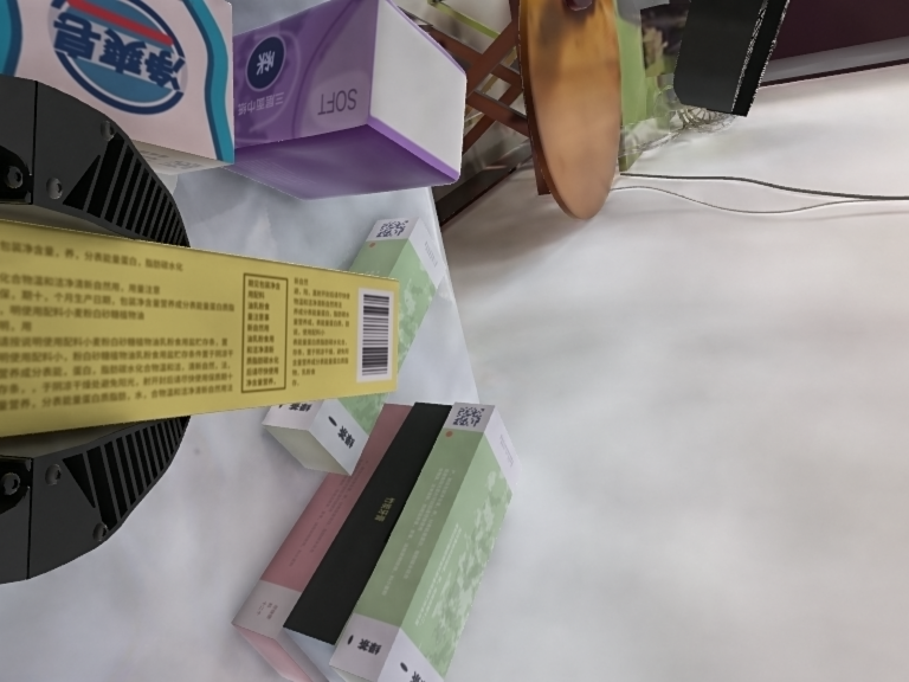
To get the tool pointing straight at the green box at (406,619), which way do I go and by how much in centimetres? Round it. Number only. Count right and down as positive.
(+5, +15)
Would the gripper still be short of the black box at (316,626) after advancing 40 cm in the direction it points?
No.
How far the fingers are from the pink box at (262,613) in centimetres? Round it. Number only.
26
What's the camera depth reading for the green box at (406,619) in centimetres? Round it. Number only.
35
Should the arm shift up or down, in the image from its camera, to be aimed at the black box at (316,626)?
down
